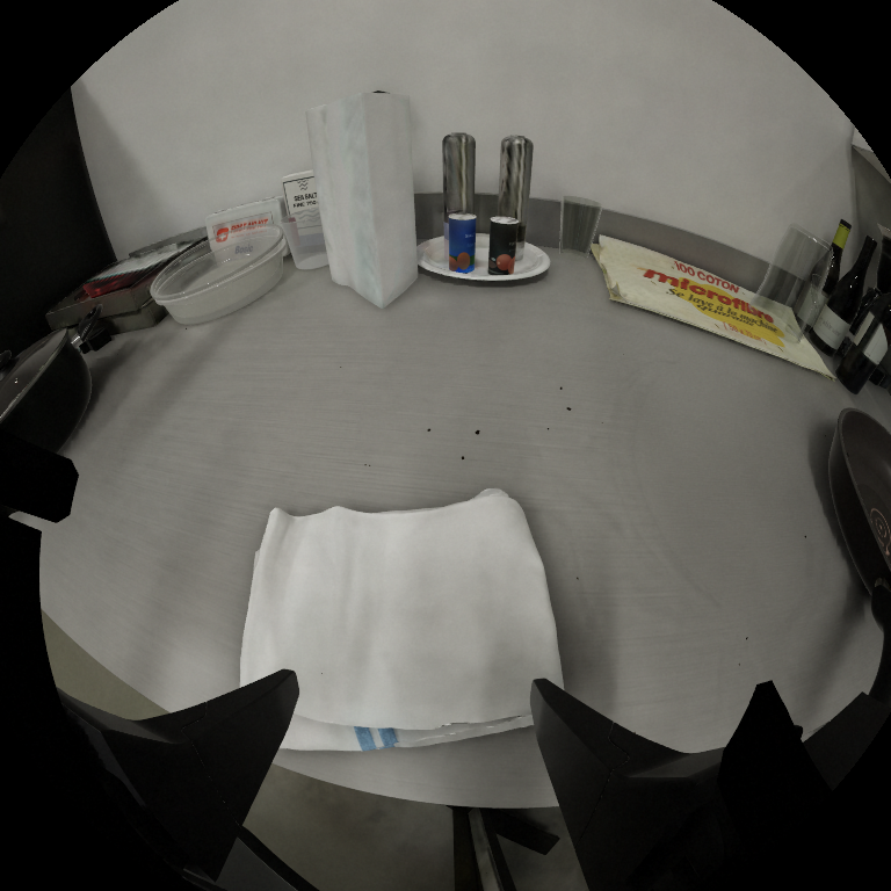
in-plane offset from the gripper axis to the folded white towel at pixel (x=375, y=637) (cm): left 3.0; down 3.1
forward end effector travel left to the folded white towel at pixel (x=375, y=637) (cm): 9.1
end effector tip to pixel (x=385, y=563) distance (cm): 12.2
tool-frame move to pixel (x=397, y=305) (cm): left 5.3; up 26.9; forward 35.2
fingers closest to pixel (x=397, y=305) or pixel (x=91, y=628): pixel (x=91, y=628)
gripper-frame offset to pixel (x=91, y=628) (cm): left 29.8; down 8.0; forward 7.9
